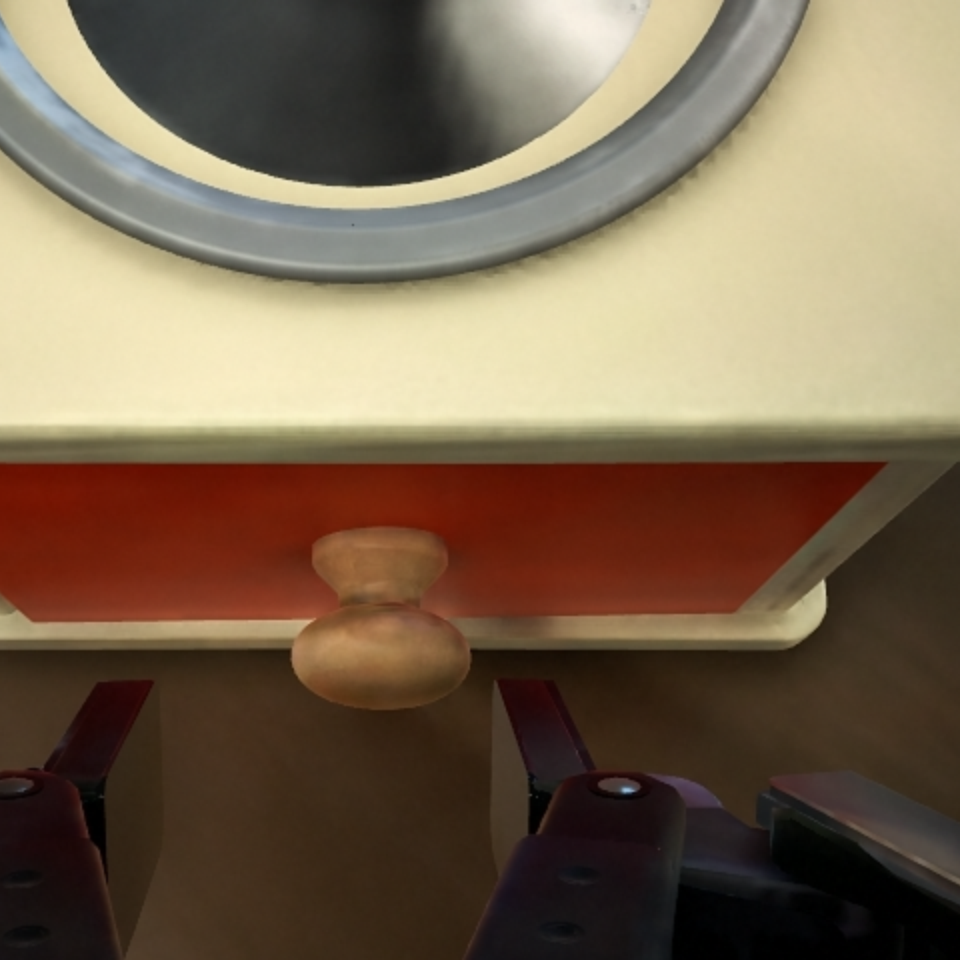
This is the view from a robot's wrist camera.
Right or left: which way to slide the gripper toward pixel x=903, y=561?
Right.

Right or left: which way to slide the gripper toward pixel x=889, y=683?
Right.

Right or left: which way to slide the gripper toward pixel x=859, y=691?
Right.

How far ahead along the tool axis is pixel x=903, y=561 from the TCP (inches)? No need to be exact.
3 inches.

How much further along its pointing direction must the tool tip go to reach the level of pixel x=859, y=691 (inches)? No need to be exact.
2 inches.

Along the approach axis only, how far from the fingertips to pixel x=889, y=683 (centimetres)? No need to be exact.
6 centimetres.

